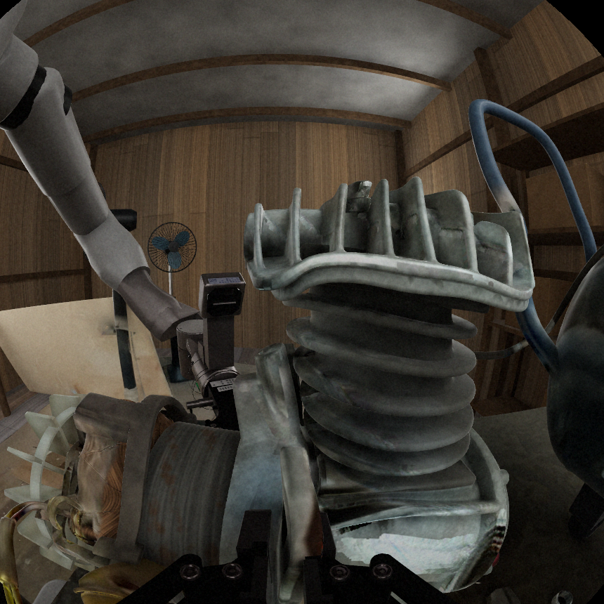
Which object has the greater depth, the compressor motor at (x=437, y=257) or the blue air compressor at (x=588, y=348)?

The blue air compressor is further.

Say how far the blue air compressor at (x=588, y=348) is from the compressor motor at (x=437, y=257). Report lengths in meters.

Approximately 0.164 meters.

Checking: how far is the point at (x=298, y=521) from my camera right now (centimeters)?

5.6 centimeters.

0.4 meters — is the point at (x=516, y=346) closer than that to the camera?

yes

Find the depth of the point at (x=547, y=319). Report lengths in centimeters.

That's 96.8 centimeters.

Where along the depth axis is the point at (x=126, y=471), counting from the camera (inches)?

Roughly 3.9 inches from the viewpoint.

